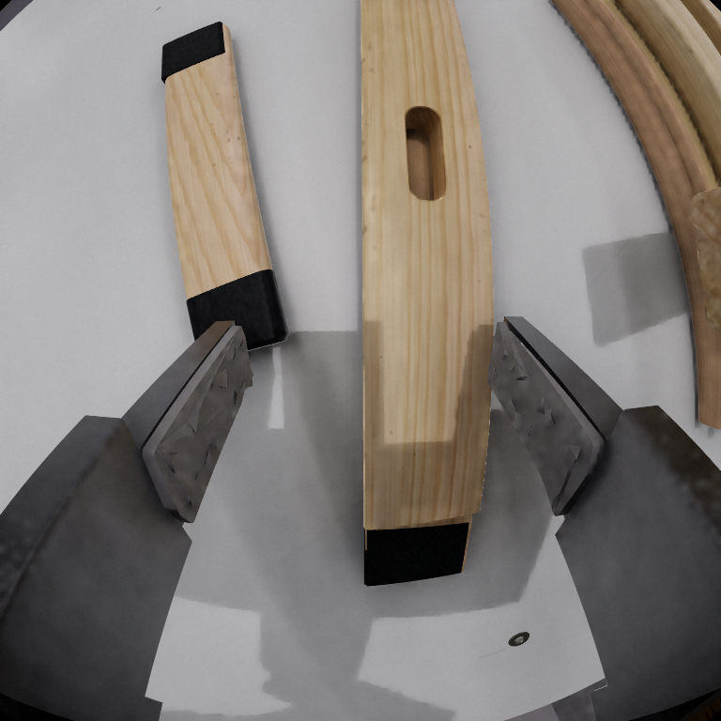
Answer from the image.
More than 40 millimeters between the camera and the wooden crossbar located at column 211, row 220? Write 1 for yes and 0 for no.
=> 1
What distance separates the wooden leg located at column 423, row 118 from the camera?
=> The depth is 86 millimeters.
hey which is further back, the surface at column 586, row 540 or the surface at column 273, row 686
=> The surface at column 273, row 686 is more distant.
